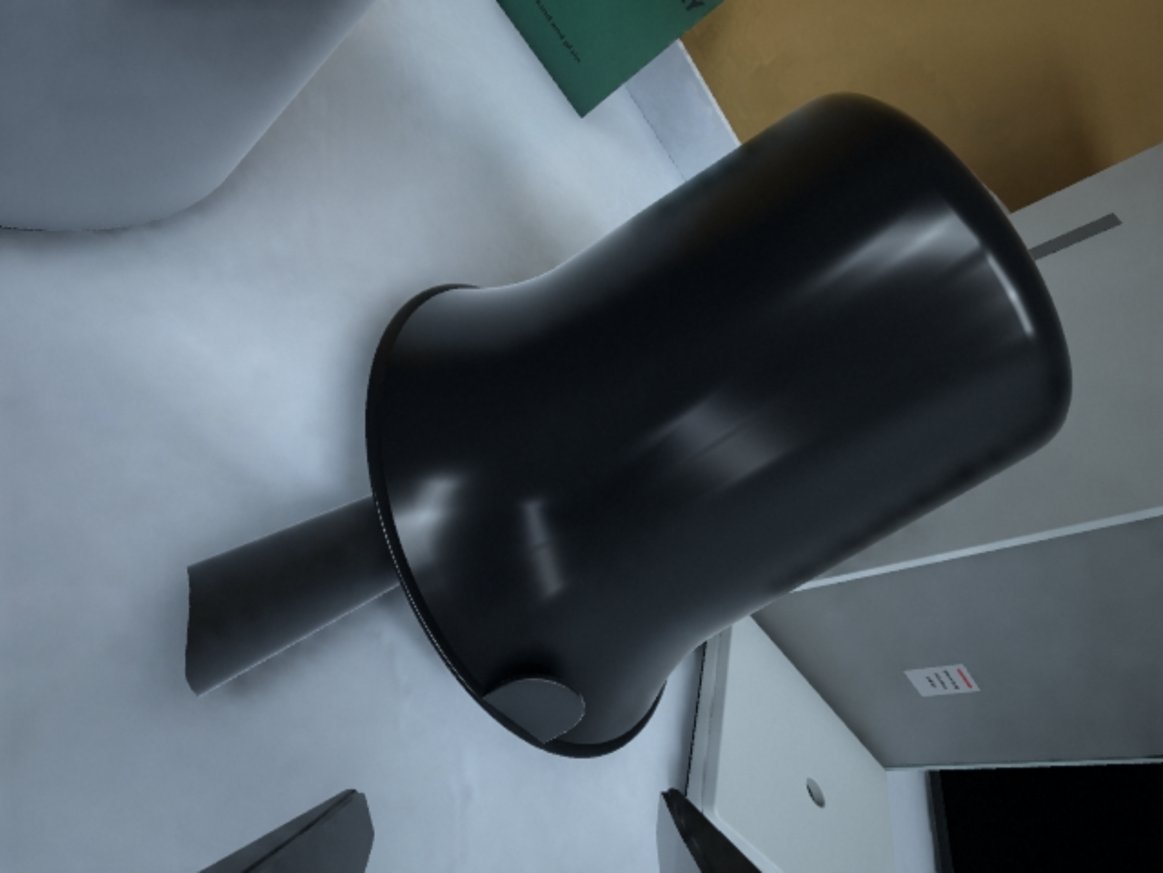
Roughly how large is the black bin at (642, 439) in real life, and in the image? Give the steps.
Real size ≈ 16.9 cm
Opposite edges: (408, 600), (986, 187)
Size in pixels = √((986 − 408)² + (600 − 187)²) = 710 px
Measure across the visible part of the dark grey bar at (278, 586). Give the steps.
Real size ≈ 2.5 cm
Opposite edges: (259, 538), (299, 640)
Size in pixels = √((299 − 259)² + (640 − 538)²) = 110 px
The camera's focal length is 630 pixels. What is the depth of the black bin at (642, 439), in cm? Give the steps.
Depth = focal length × real size / size in pixels = 630 × 16.9 / 710 = 15.0 cm
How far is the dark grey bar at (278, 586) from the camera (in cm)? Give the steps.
Depth = focal length × real size / size in pixels = 630 × 2.5 / 110 = 14.3 cm
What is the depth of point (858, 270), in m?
0.15
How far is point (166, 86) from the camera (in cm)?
11.9
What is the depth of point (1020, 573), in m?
0.25
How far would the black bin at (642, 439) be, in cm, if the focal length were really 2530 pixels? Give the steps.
Depth = focal length × real size / size in pixels = 2530 × 16.9 / 710 = 60.2 cm
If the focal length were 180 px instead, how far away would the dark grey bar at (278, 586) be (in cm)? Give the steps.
Depth = focal length × real size / size in pixels = 180 × 2.5 / 110 = 4.1 cm
